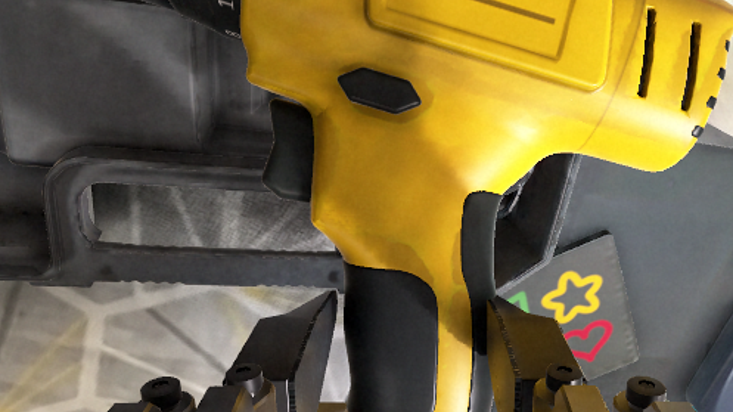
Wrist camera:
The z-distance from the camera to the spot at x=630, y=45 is 12.8 centimetres.
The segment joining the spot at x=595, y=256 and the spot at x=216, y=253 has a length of 17.1 centimetres.
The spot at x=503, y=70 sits 13.4 centimetres from the camera.
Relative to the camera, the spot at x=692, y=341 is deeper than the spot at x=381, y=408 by 15.7 centimetres.
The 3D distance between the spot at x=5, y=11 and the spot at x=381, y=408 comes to 15.6 centimetres.
